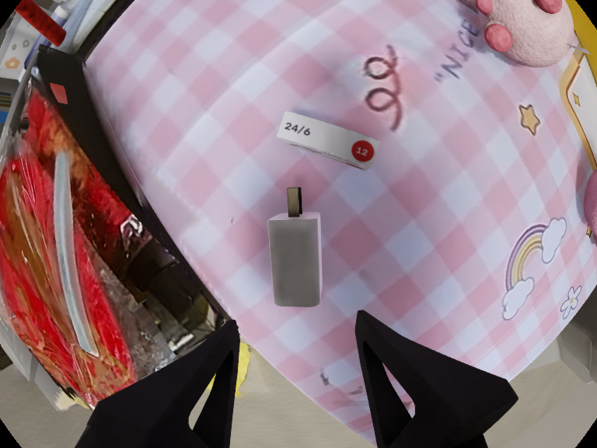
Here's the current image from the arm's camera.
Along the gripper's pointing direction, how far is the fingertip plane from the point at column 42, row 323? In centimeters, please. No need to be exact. roughly 4 centimeters
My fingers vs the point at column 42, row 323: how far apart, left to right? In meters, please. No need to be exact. 0.32 meters to the left
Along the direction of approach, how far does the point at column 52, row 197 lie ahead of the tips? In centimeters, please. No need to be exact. roughly 3 centimeters
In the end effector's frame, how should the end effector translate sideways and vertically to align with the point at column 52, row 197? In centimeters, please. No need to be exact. 18 centimeters to the left; 6 centimeters up
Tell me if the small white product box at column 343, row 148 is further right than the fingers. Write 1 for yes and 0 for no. 1
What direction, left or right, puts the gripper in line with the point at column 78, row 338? left
